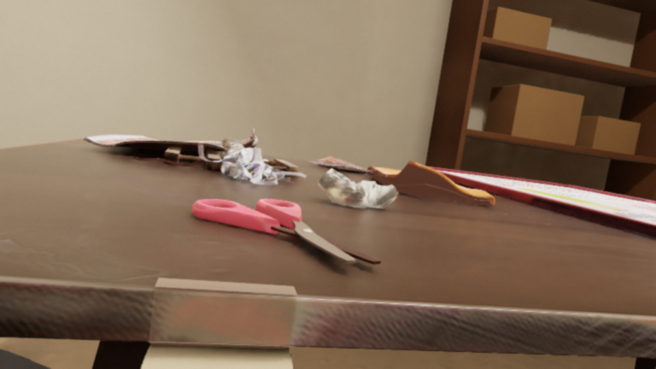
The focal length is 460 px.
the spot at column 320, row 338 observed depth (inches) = 6.6
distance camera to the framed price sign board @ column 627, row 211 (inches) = 23.3
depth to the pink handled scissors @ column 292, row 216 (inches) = 10.7
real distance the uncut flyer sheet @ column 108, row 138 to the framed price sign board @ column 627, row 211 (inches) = 27.2
